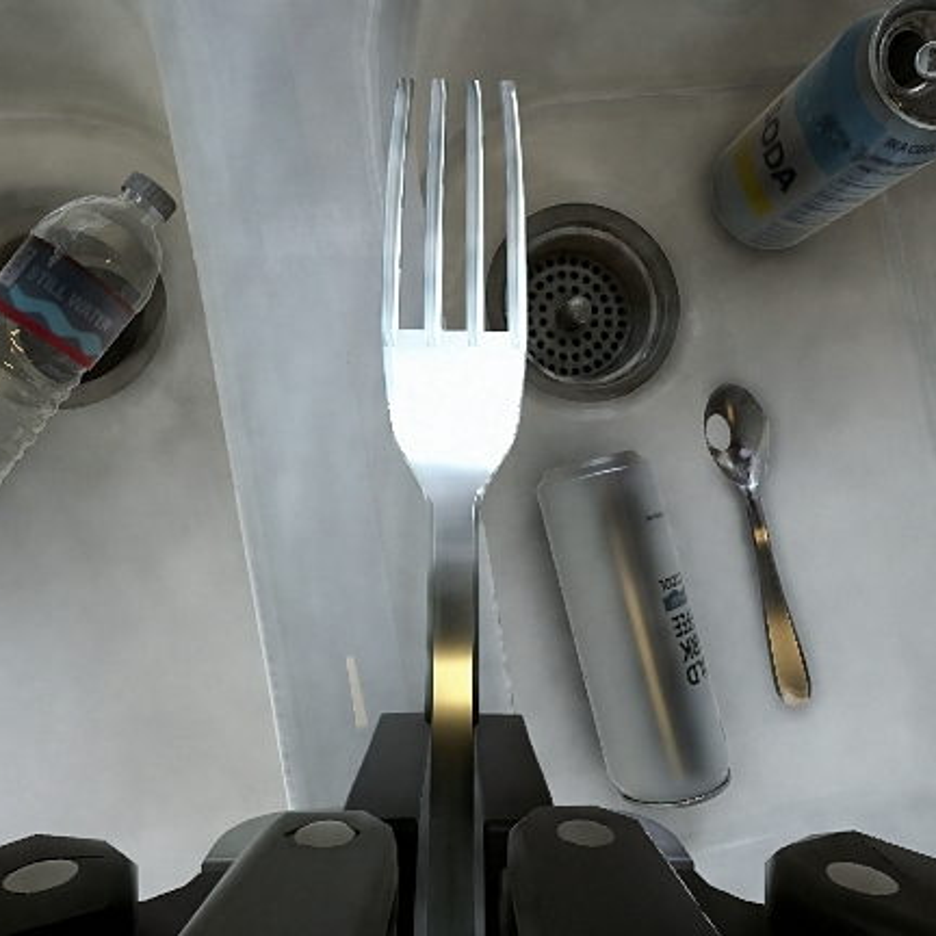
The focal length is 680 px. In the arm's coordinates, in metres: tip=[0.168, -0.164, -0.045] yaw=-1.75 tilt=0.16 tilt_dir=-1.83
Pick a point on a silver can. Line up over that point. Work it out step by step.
Silver can: at (622, 631)
Where the gripper would land: (411, 690)
Gap right in the picture ≈ 0.108 m
Gap up in the picture ≈ -0.014 m (measured in the arm's xy plane; from this camera angle, the point appears above the landing spot)
Picture right, in the arm's axes = (cos(yaw), sin(yaw)) = (cos(-1.75), sin(-1.75)) = (-0.178, -0.984)
Picture up, in the arm's axes = (-sin(yaw), cos(yaw)) = (0.984, -0.178)
Move = gap right × picture right + gap up × picture up = 0.108 × (-0.178, -0.984) + (-0.014) × (0.984, -0.178) = (-0.033, -0.104) m
Target = tip + move = (0.168, -0.164) + (-0.033, -0.104) = (0.135, -0.268) m
Distance to move = √((-0.033)² + (-0.104)²) = 0.109 m
Already lined up (within 0.02 m)? 0.109 ≥ 0.02, so no
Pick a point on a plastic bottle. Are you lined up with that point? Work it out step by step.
Plastic bottle: at (18, 380)
Where the gripper would land: (411, 690)
Gap right in the picture ≈ -0.167 m
Gap up in the picture ≈ 0.101 m
Picture right, in the arm's axes = (cos(yaw), sin(yaw)) = (cos(-1.75), sin(-1.75)) = (-0.178, -0.984)
Picture up, in the arm's axes = (-sin(yaw), cos(yaw)) = (0.984, -0.178)
Move = gap right × picture right + gap up × picture up = -0.167 × (-0.178, -0.984) + 0.101 × (0.984, -0.178) = (0.129, 0.146) m
Target = tip + move = (0.168, -0.164) + (0.129, 0.146) = (0.297, -0.018) m
Distance to move = √(0.129² + 0.146²) = 0.195 m
Lined up (within 0.02 m)? 0.195 ≥ 0.02, so no
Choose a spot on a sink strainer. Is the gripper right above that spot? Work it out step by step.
Sink strainer: at (599, 315)
Where the gripper would land: (411, 690)
Gap right in the picture ≈ 0.132 m
Gap up in the picture ≈ 0.152 m
Picture right, in the arm's axes = (cos(yaw), sin(yaw)) = (cos(-1.75), sin(-1.75)) = (-0.178, -0.984)
Picture up, in the arm's axes = (-sin(yaw), cos(yaw)) = (0.984, -0.178)
Move = gap right × picture right + gap up × picture up = 0.132 × (-0.178, -0.984) + 0.152 × (0.984, -0.178) = (0.126, -0.157) m
Target = tip + move = (0.168, -0.164) + (0.126, -0.157) = (0.294, -0.321) m
Distance to move = √(0.126² + (-0.157)²) = 0.201 m
Lined up (within 0.02 m)? 0.201 ≥ 0.02, so no
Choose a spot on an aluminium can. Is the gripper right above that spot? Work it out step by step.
Aluminium can: at (895, 115)
Where the gripper would land: (411, 690)
Gap right in the picture ≈ 0.197 m
Gap up in the picture ≈ 0.192 m
Picture right, in the arm's axes = (cos(yaw), sin(yaw)) = (cos(-1.75), sin(-1.75)) = (-0.178, -0.984)
Picture up, in the arm's axes = (-sin(yaw), cos(yaw)) = (0.984, -0.178)
Move = gap right × picture right + gap up × picture up = 0.197 × (-0.178, -0.984) + 0.192 × (0.984, -0.178) = (0.154, -0.228) m
Target = tip + move = (0.168, -0.164) + (0.154, -0.228) = (0.322, -0.392) m
Distance to move = √(0.154² + (-0.228)²) = 0.275 m
Lined up (within 0.02 m)? 0.275 ≥ 0.02, so no
